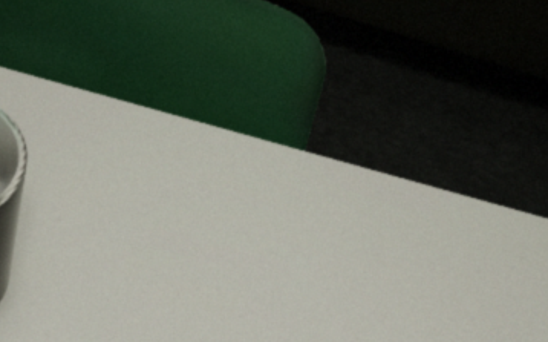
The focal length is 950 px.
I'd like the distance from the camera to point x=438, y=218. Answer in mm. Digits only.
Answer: 638
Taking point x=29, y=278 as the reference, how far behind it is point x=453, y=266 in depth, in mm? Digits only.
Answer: 90
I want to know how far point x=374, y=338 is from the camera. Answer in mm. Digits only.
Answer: 559
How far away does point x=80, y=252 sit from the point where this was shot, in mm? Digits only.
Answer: 544
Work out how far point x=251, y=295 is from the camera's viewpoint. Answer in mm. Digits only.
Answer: 556
